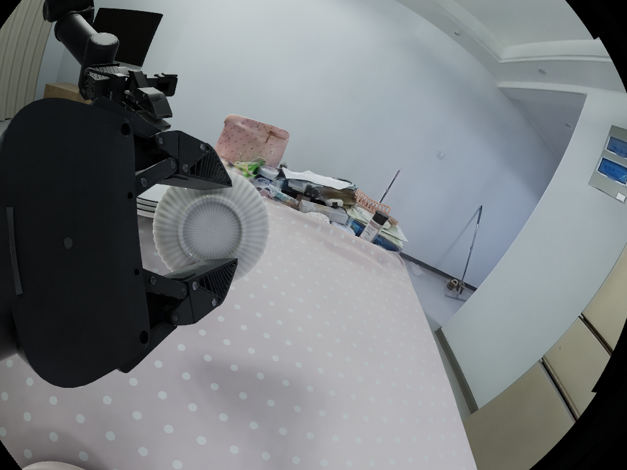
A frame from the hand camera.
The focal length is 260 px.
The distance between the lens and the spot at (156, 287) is 92 millimetres.
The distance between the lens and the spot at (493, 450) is 633 millimetres.
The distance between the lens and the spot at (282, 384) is 256 millimetres.
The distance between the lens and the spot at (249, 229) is 206 millimetres.
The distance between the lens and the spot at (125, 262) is 63 millimetres.
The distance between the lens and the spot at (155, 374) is 191 millimetres.
